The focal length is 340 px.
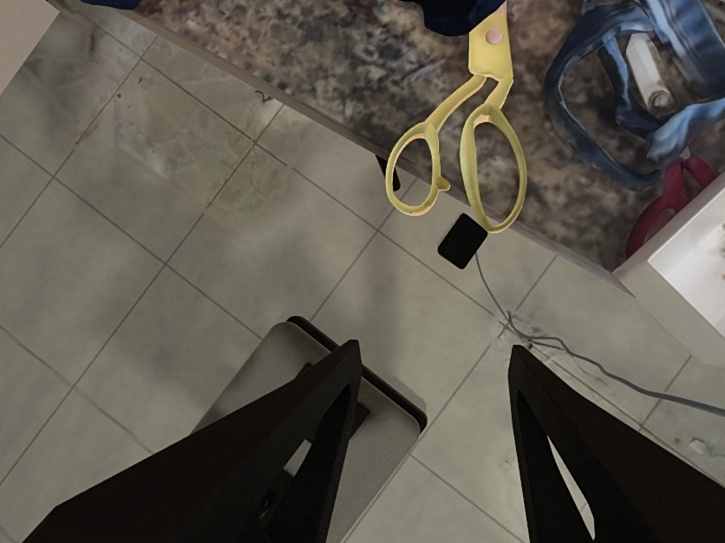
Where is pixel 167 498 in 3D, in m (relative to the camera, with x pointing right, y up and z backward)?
(-0.024, -0.031, -0.049)

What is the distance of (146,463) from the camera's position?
0.057 m

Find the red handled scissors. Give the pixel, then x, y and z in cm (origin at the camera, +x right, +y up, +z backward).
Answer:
(672, 170), at (18.9, 6.0, -17.1)

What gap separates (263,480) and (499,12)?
0.270 m

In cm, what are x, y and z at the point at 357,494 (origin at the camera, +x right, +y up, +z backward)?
(1.2, -54.8, -78.7)

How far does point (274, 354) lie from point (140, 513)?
34.60 inches

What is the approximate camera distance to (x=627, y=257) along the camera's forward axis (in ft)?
0.567

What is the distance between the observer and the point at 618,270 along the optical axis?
0.531 feet

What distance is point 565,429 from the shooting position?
0.056m

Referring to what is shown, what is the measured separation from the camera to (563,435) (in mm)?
57

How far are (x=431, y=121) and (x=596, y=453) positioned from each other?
0.667 ft

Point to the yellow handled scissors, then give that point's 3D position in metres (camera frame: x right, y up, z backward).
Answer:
(483, 38), at (0.082, 0.142, -0.210)

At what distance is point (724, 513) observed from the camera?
0.103ft

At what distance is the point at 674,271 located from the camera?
159mm

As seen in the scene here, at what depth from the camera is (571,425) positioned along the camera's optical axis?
0.054m

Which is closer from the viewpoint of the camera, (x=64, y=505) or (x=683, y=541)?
(x=683, y=541)
